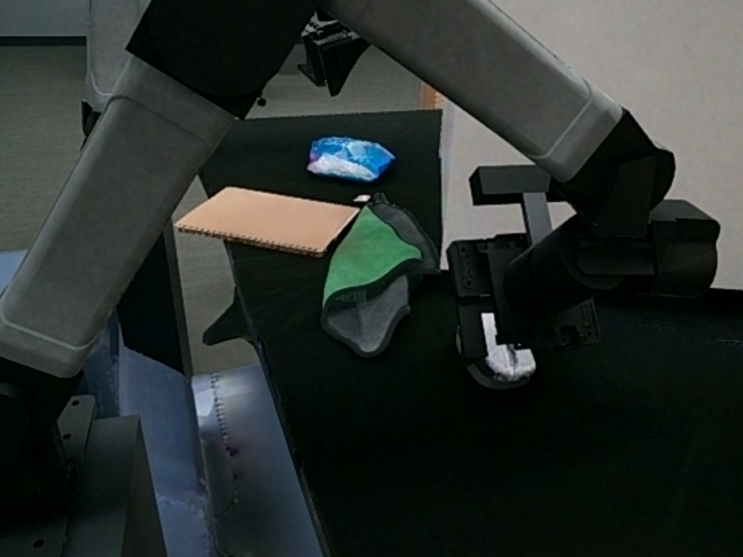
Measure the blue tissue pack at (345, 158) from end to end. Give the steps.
True size ≈ 13.0 cm
Opposite edges: (310, 153), (388, 164)
Size in pixels = √((388 - 310)² + (164 - 153)²) = 79 px
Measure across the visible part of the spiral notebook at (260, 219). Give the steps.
True size ≈ 21.3 cm
Opposite edges: (194, 208), (341, 233)
Size in pixels = √((341 - 194)² + (233 - 208)²) = 149 px
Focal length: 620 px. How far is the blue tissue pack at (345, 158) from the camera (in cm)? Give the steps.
Depth = focal length × true size / size in pixels = 620 × 13.0 / 79 = 102.0 cm
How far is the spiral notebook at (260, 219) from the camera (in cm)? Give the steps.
Depth = focal length × true size / size in pixels = 620 × 21.3 / 149 = 88.6 cm
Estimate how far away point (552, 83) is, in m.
0.355
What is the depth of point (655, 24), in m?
0.568
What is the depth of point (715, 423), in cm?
55.8
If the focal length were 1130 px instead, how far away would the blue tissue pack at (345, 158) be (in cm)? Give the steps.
Depth = focal length × true size / size in pixels = 1130 × 13.0 / 79 = 185.9 cm
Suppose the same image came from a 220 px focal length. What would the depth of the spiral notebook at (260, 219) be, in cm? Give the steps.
Depth = focal length × true size / size in pixels = 220 × 21.3 / 149 = 31.4 cm
